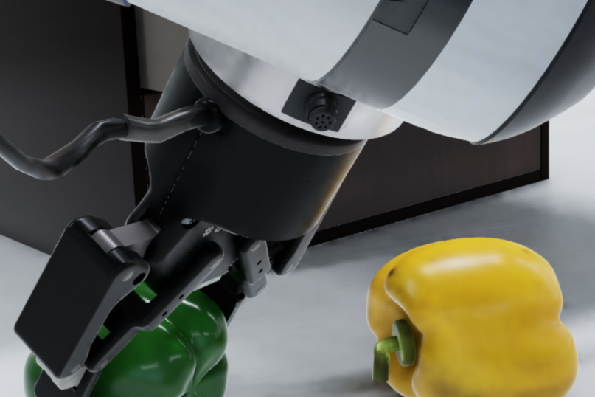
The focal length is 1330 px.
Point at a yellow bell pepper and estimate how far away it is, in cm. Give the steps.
Position in the image: (503, 301)
Opposite edges: (366, 317), (559, 317)
Apparent span = 559 - 366 = 193 px
Actual span ≈ 8.6 cm
Depth = focal length × actual span / apparent span = 1330 × 8.6 / 193 = 59.3 cm
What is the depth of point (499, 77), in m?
0.32
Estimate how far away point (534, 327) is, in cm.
55.7
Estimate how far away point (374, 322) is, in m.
0.60
